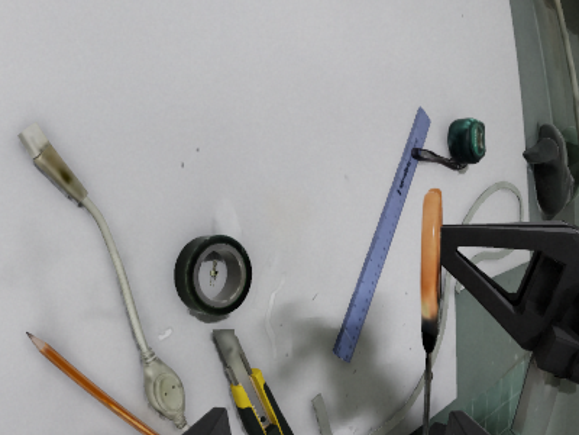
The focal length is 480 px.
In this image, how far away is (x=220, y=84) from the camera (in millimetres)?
367

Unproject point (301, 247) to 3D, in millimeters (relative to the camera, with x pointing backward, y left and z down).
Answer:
(-423, -11, 26)

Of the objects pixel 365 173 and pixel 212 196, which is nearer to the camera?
pixel 212 196

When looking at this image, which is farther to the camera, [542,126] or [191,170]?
[542,126]

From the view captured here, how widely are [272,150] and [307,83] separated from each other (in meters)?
0.08

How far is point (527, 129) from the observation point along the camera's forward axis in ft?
2.77

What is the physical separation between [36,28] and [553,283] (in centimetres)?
34.0

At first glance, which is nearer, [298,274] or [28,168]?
[28,168]

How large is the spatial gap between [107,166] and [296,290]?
7.73 inches

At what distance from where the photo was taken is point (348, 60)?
47.2 cm

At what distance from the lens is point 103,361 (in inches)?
11.61

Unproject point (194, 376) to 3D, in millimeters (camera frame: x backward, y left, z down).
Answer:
(-343, 73, 117)

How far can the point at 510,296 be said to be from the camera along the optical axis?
0.835 feet

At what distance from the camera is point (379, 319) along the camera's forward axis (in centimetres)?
49.9

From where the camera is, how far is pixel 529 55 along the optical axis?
2.884ft

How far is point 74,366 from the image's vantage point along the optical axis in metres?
0.28

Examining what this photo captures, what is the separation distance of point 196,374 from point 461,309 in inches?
16.83
